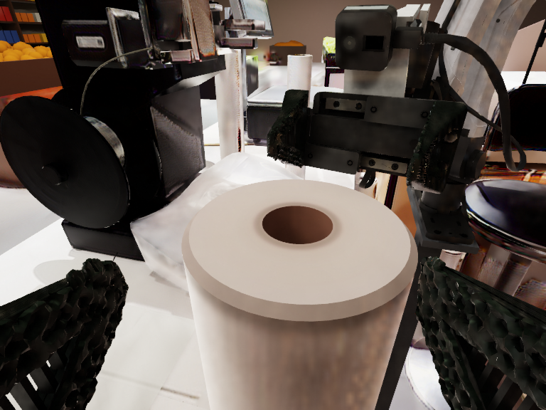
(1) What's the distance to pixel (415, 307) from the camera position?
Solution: About 0.655 meters
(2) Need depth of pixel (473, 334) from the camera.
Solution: About 0.068 meters
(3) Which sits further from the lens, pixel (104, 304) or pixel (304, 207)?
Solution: Pixel (304, 207)
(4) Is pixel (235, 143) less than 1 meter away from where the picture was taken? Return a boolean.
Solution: True
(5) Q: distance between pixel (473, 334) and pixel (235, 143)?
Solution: About 0.710 meters
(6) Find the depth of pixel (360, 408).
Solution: About 0.152 meters
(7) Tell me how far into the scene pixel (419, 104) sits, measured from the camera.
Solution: About 0.230 meters
